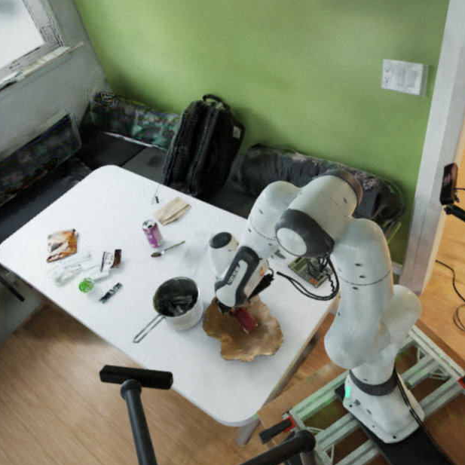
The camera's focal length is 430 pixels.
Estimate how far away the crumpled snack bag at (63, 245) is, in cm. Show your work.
Physical span: about 14.0 cm
Endpoints: (47, 245), (76, 245)
Apparent span = 76 - 47 = 29 px
Distance from the camera = focal length * physical span / apparent span = 430 * 14.0 / 29 = 207.6 cm
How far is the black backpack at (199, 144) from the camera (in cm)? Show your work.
Physical span: about 34.8 cm
Endpoints: (174, 134), (235, 159)
Apparent span = sqrt((235 - 174)^2 + (159 - 134)^2) = 66 px
Distance from the camera = focal length * physical span / apparent span = 430 * 34.8 / 66 = 226.7 cm
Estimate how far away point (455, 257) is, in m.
2.457
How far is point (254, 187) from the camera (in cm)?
226.4
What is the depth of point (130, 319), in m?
1.654
